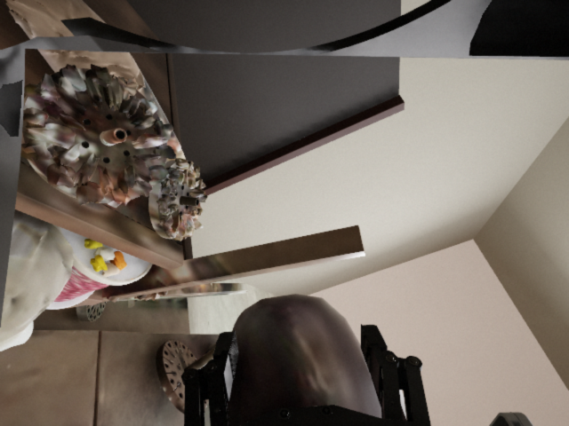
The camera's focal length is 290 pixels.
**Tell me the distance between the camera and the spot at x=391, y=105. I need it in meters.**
approximately 0.870 meters

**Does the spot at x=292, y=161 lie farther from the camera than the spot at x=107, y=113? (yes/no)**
yes

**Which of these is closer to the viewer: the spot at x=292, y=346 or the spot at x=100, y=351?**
the spot at x=292, y=346

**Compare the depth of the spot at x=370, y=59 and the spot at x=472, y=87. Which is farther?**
the spot at x=472, y=87

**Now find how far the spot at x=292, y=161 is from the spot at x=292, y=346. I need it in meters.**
approximately 1.399 meters

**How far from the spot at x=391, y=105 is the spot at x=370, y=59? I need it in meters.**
approximately 0.172 meters

